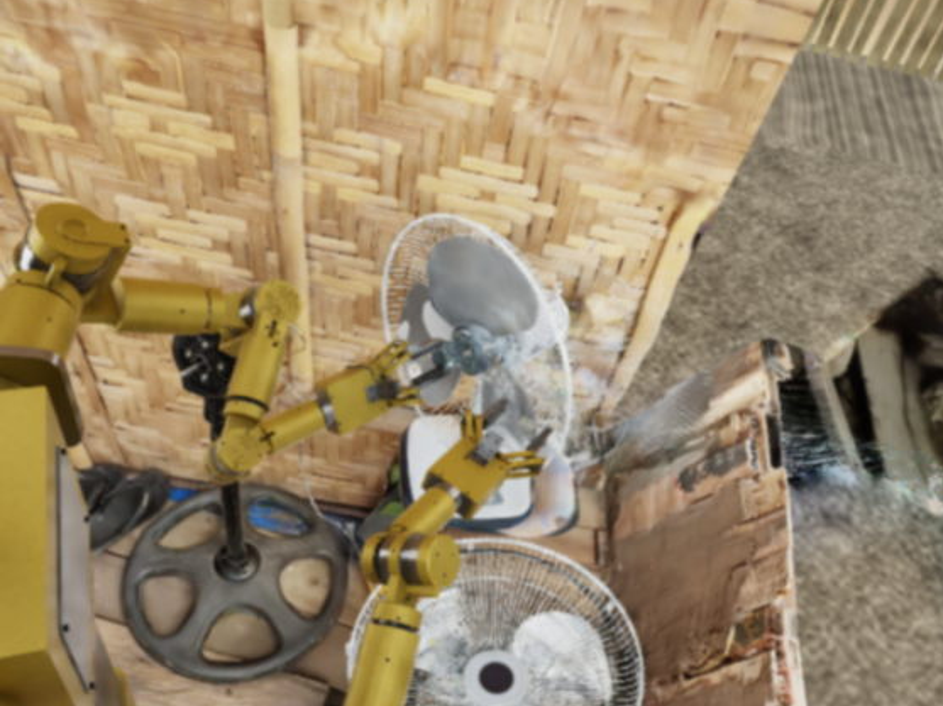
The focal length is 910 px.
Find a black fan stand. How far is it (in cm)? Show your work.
Location: (248, 571)
Opposite edges: (140, 639), (329, 526)
Size in pixels = √((329 − 140)² + (639 − 526)²) = 220 px
Physical size ≈ 50.9 cm
Distance = focal length × physical size / size in pixels = 910 × 50.9 / 220 = 210.5 cm
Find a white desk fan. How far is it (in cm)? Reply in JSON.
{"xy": [522, 342], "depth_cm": 159.2}
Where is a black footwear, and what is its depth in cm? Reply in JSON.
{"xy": [127, 493], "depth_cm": 229.2}
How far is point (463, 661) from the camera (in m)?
1.57
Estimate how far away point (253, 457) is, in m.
1.30
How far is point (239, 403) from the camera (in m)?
1.35
